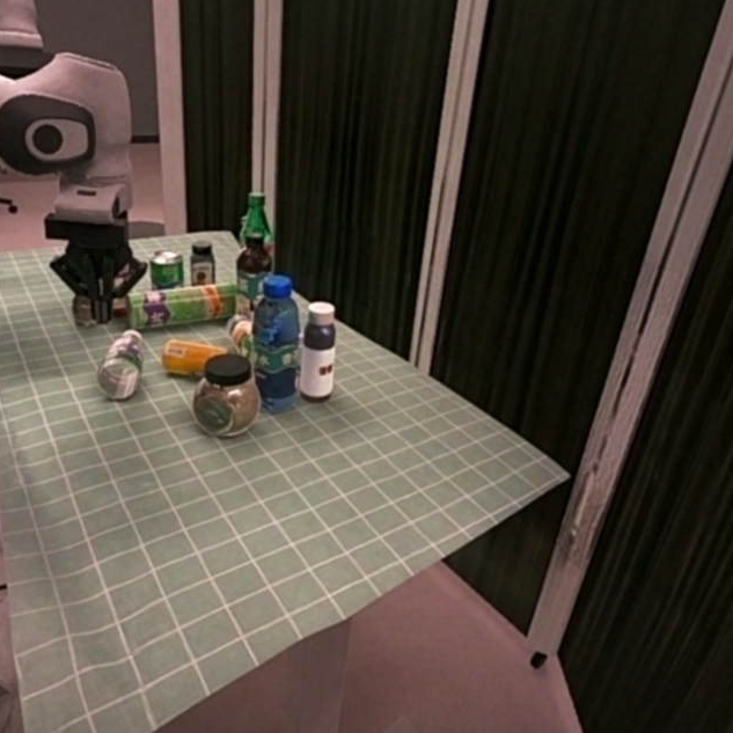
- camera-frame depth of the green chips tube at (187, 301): 1.091 m.
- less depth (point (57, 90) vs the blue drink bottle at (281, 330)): Point (57, 90).
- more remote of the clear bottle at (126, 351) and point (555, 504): Point (555, 504).
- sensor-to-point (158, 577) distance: 0.630 m.
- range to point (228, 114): 1.605 m.
